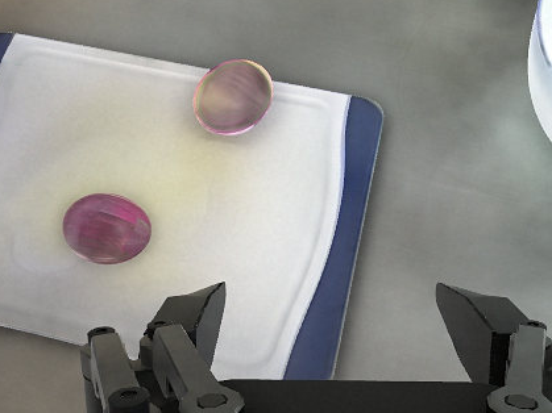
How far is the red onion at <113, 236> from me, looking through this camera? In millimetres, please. Looks like 335 millimetres.
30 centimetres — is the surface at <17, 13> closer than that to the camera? no
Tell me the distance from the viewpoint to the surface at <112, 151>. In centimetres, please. The camera is 38.1 centimetres from the surface at <112, 151>.
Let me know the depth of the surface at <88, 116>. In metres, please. Roughly 0.393 metres.
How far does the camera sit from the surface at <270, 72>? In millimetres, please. It's about 416 millimetres away.
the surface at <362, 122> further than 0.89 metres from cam no
